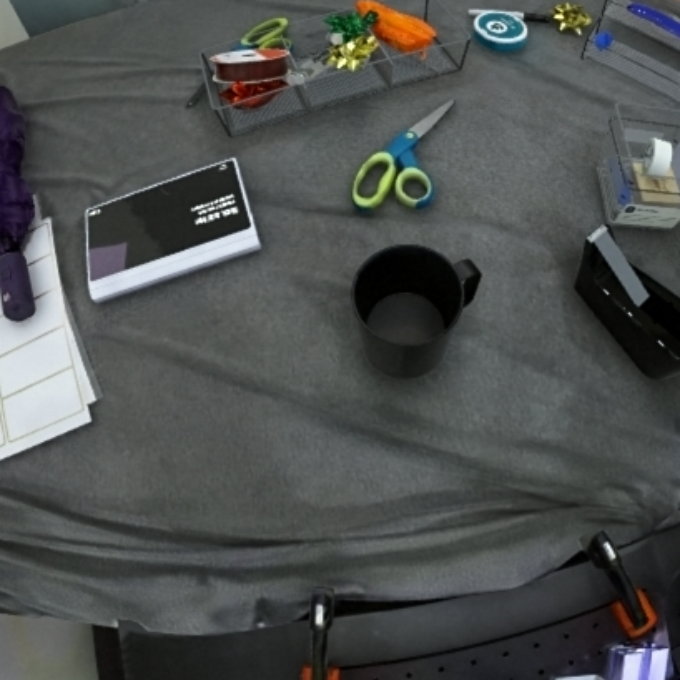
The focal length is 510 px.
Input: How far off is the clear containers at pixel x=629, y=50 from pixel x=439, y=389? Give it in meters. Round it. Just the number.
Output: 0.58
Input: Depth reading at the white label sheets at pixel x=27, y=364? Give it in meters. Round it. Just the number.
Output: 0.49
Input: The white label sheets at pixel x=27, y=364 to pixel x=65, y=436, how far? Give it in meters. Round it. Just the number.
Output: 0.10
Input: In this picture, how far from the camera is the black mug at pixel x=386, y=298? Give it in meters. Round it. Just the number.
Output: 0.45
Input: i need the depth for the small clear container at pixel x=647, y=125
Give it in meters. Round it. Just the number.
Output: 0.44
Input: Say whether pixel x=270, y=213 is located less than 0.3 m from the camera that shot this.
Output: no
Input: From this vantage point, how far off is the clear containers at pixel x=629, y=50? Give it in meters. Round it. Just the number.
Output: 0.58
